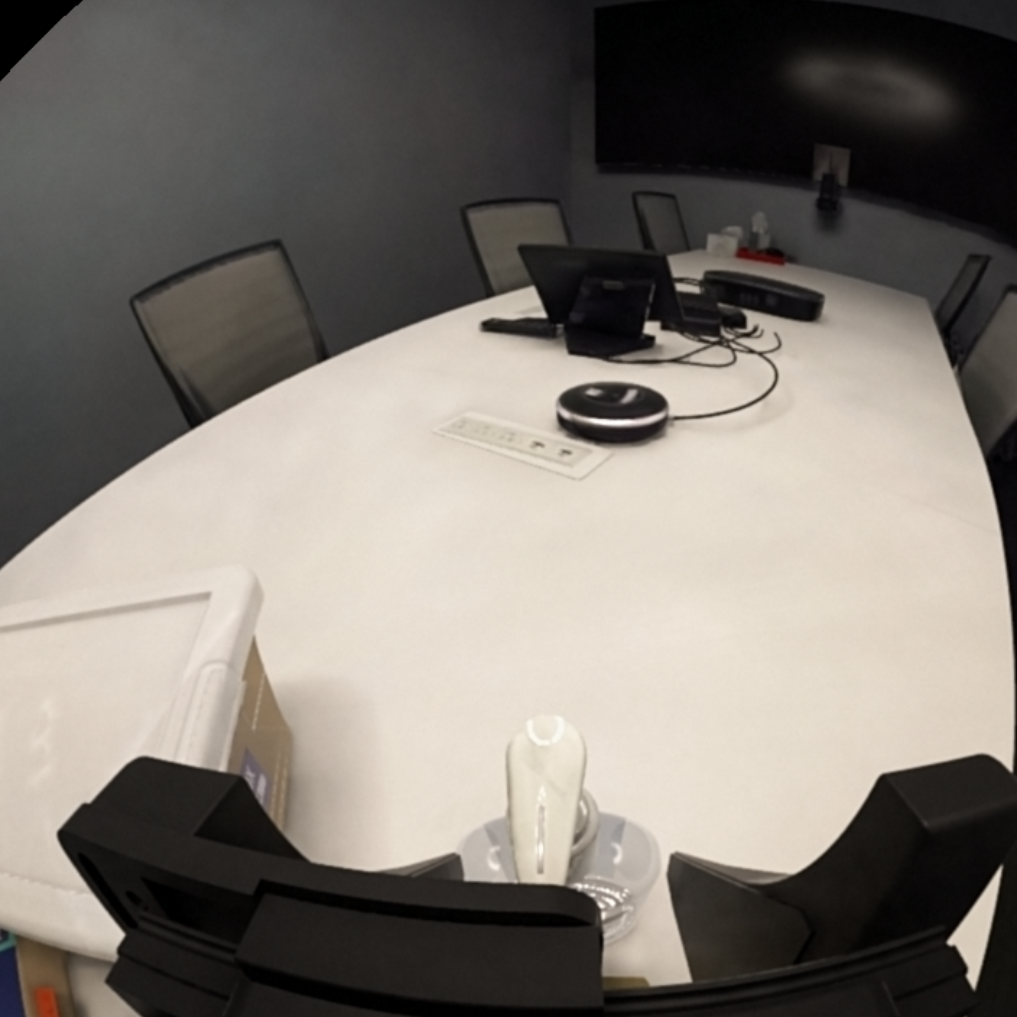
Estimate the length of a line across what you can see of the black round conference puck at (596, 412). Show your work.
Physical span ~ 13.0 cm
Opposite edges: (556, 412), (668, 412)
Span in the image = 668 - 556 = 112 px
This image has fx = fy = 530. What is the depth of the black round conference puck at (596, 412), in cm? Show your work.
Distance = focal length * physical span / span in the image = 530 * 13.0 / 112 = 61.5 cm
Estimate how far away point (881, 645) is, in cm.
35.5
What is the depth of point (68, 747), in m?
0.152
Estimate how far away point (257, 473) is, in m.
0.562
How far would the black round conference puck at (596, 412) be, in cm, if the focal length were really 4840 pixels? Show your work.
Distance = focal length * physical span / span in the image = 4840 * 13.0 / 112 = 561.8 cm
